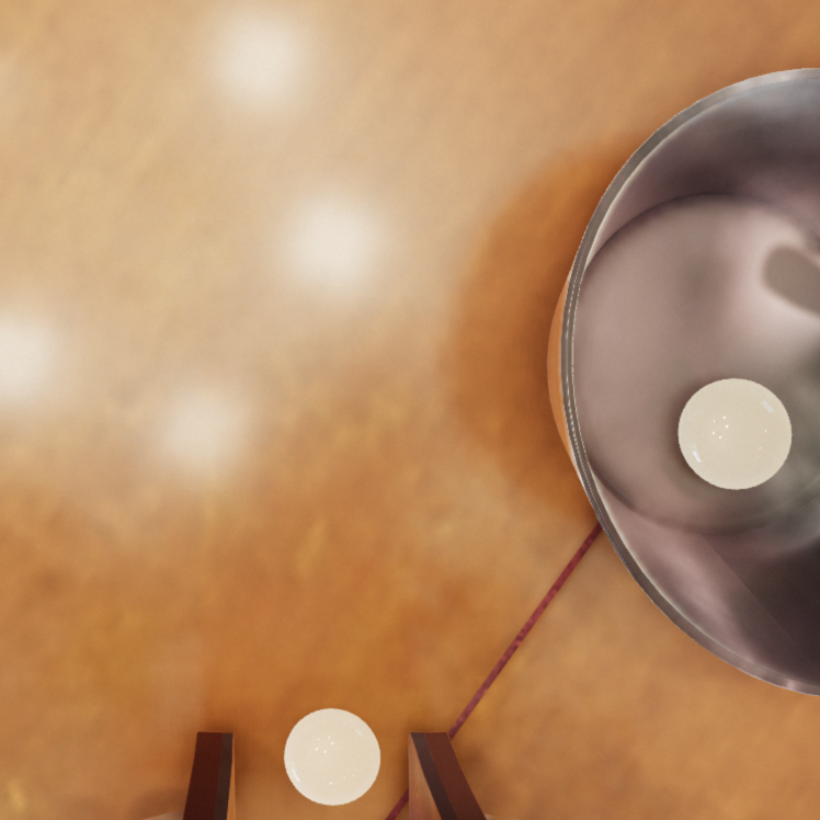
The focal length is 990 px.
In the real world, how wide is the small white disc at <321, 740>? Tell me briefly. To grasp the small white disc at <321, 740>, the gripper must open about 0.7 in.
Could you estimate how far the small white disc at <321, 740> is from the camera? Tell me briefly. From the viewpoint of this photo, the small white disc at <321, 740> is 7.2 in away.
